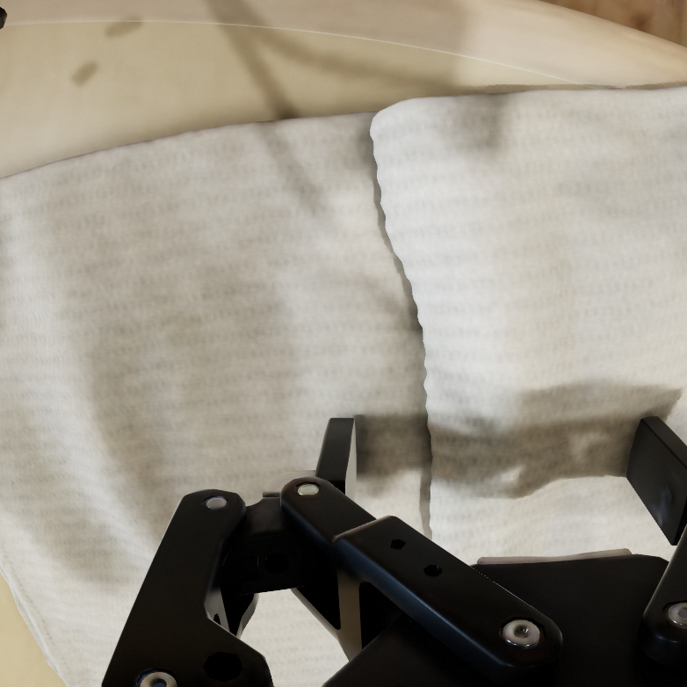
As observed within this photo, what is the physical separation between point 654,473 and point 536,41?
0.122 meters

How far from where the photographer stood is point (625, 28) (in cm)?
13.4

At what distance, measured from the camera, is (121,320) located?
0.153 meters

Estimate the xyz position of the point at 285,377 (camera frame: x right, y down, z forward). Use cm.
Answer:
(-1.7, 1.0, 16.2)

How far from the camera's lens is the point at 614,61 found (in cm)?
13.2

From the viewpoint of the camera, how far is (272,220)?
146 millimetres

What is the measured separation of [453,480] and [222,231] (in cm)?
9.2

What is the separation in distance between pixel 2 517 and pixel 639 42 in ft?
0.870

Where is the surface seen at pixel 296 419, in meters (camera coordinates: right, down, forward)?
(-0.014, 0.022, 0.165)

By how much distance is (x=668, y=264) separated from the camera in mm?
129

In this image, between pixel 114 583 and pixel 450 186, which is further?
pixel 114 583

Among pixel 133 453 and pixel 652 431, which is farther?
pixel 133 453

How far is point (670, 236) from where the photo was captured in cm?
12.8

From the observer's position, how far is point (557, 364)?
5.35 inches

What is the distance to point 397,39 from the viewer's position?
0.448 ft

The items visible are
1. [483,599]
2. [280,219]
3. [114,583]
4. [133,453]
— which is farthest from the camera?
[114,583]

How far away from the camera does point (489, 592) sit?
0.256 ft

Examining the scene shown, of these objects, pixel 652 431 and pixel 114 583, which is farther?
pixel 114 583

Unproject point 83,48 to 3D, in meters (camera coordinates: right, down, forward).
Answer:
(-0.079, -0.086, 0.143)

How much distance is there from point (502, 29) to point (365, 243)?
0.228ft

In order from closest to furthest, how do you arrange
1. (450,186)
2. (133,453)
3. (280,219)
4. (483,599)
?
(483,599) < (450,186) < (280,219) < (133,453)

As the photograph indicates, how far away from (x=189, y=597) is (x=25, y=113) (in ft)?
0.486

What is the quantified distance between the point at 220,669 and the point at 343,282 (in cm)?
10.1
